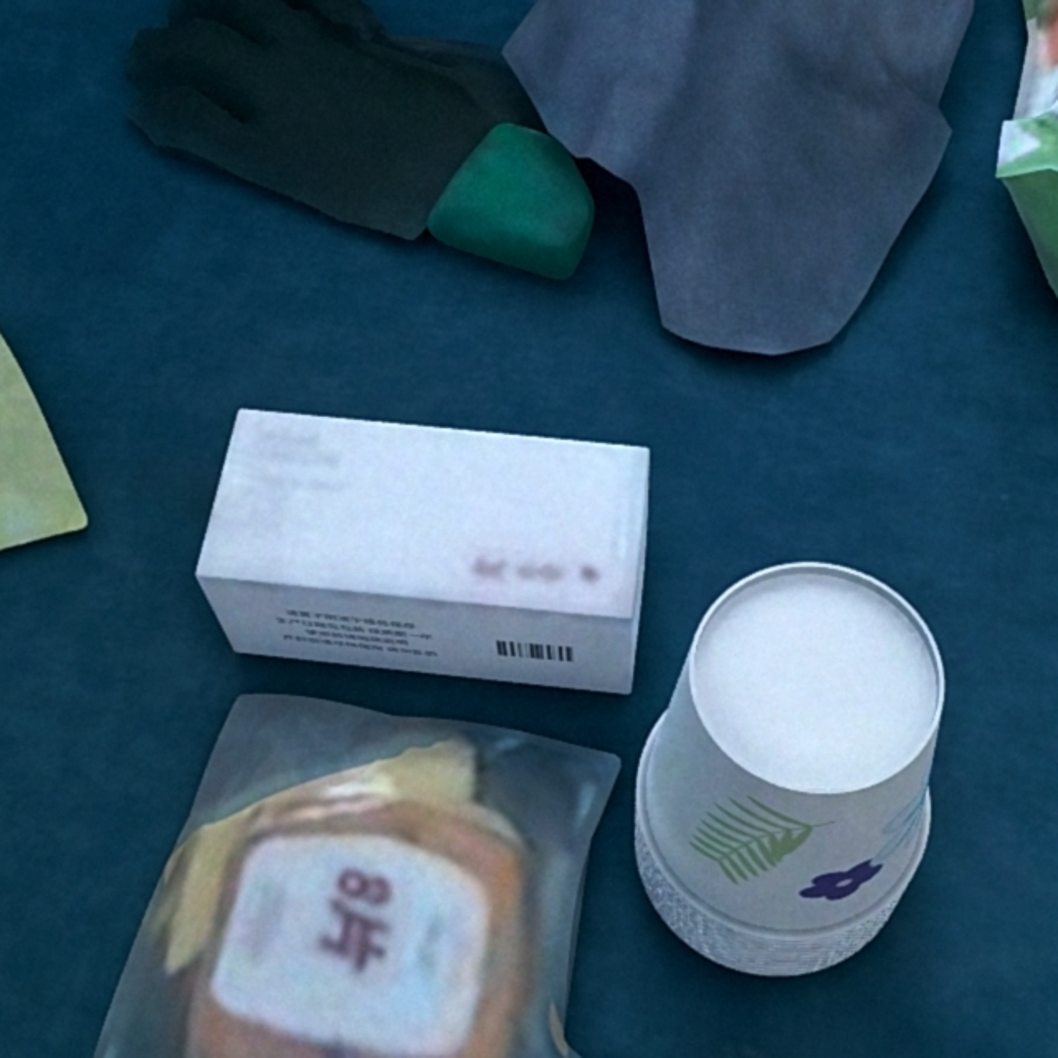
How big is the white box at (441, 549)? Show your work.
True span ≈ 13.1 cm
Edges: (208, 525), (642, 571)
Apparent span = √((642 − 208)² + (571 − 525)²) = 436 px
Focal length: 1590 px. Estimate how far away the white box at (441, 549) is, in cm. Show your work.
Depth = focal length × true span / apparent span = 1590 × 13.1 / 436 = 47.8 cm
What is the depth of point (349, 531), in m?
0.47
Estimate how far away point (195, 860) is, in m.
0.48
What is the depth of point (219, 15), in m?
0.64
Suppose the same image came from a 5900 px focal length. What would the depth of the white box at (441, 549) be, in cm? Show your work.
Depth = focal length × true span / apparent span = 5900 × 13.1 / 436 = 177.3 cm
